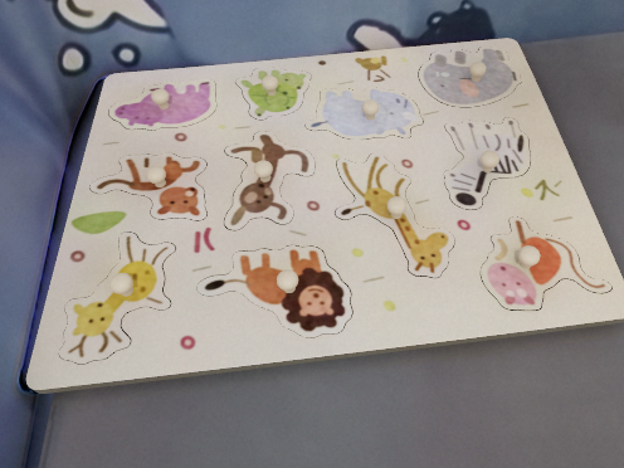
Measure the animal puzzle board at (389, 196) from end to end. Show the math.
True size ≈ 28.7 cm
Edge pixels: (62, 235), (578, 175)
Apparent size = √((578 - 62)² + (235 - 175)²) = 519 px
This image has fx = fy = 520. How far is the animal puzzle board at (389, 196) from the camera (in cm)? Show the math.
Distance from the camera = focal length · true size / apparent size = 520 · 28.7 / 519 = 28.8 cm
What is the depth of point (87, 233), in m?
0.281
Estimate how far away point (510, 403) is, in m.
0.233
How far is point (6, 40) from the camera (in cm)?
29.3
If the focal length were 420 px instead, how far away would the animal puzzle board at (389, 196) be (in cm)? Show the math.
Distance from the camera = focal length · true size / apparent size = 420 · 28.7 / 519 = 23.2 cm
